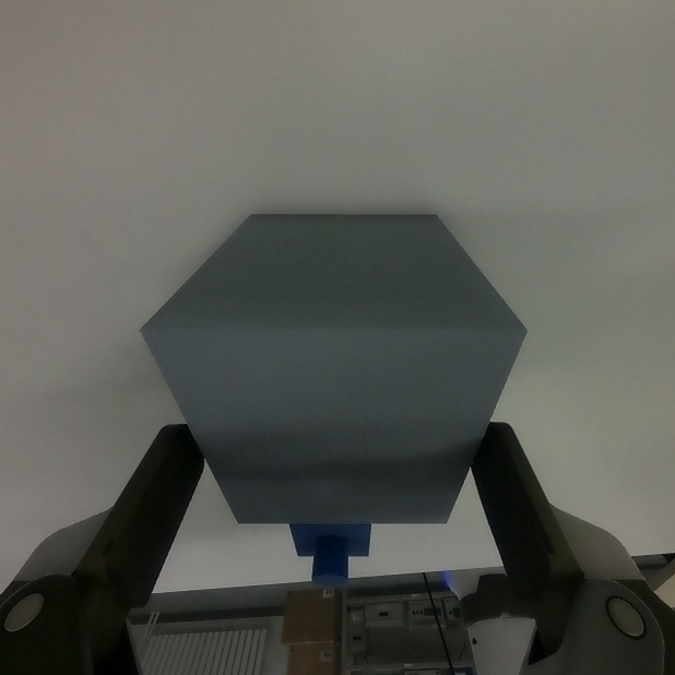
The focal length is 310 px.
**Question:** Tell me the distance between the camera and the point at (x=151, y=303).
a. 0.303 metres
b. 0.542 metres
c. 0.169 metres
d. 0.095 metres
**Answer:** c.

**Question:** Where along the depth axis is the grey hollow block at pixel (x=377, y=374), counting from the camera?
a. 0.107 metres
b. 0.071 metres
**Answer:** b.

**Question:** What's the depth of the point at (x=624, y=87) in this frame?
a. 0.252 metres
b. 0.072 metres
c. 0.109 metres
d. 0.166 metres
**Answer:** c.

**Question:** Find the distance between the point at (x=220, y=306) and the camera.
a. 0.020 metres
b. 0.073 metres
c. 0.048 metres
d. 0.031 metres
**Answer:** b.

